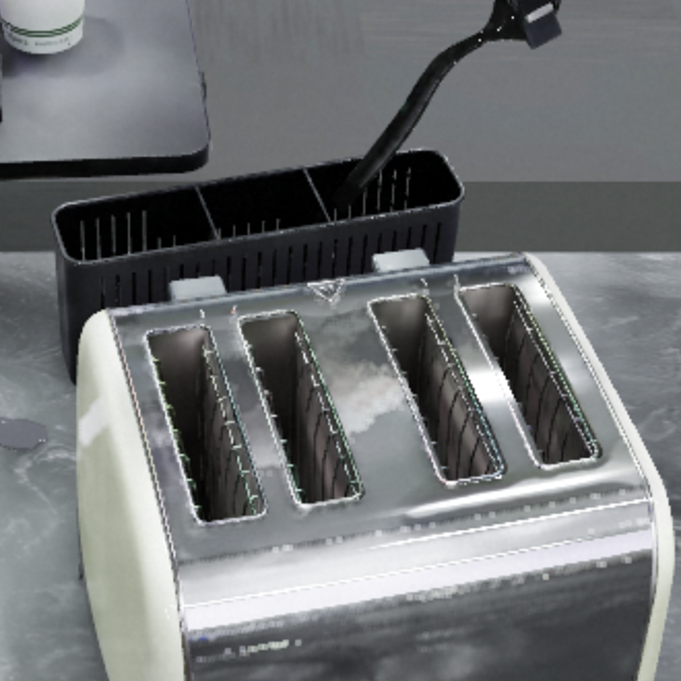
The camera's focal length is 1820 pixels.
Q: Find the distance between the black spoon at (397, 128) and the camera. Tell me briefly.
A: Looks like 114.8 cm.
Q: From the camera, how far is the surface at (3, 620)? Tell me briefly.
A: Around 102.7 cm.
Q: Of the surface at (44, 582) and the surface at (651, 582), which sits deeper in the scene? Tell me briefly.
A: Probably the surface at (44, 582).
